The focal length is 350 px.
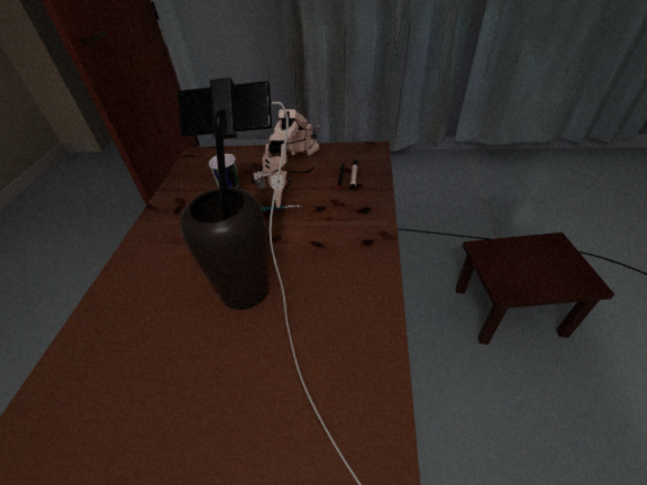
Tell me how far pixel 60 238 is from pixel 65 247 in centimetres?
11.8

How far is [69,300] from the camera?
1754 millimetres

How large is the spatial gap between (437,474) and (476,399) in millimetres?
312

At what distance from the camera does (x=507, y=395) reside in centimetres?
136.2

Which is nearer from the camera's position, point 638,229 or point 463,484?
point 463,484

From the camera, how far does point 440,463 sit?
3.970ft

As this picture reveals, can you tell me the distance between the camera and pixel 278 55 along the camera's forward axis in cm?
223.7

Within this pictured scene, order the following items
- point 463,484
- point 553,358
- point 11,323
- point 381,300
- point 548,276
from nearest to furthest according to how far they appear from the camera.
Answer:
point 381,300 → point 463,484 → point 548,276 → point 553,358 → point 11,323

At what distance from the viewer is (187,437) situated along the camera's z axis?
1.972 ft

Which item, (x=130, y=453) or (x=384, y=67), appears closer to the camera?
(x=130, y=453)

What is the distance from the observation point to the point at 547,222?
6.581 feet

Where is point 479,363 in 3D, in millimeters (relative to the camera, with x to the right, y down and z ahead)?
(607, 478, 1454)

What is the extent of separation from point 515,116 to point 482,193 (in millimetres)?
546

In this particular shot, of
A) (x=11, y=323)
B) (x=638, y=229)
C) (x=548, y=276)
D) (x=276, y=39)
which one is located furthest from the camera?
(x=276, y=39)

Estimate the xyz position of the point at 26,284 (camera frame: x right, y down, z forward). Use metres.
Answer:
(-1.654, 0.234, 1.843)

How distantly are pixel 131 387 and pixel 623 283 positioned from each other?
2009mm

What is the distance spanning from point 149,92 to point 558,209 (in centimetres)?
243.7

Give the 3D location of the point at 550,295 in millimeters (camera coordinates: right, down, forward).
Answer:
(790, 187, 1309)

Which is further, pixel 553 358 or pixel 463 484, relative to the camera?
pixel 553 358

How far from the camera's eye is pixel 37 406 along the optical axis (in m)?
0.64

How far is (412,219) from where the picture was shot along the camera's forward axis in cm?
207.6

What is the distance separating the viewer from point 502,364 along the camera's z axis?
4.751ft

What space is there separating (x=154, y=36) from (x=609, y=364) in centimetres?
276.9
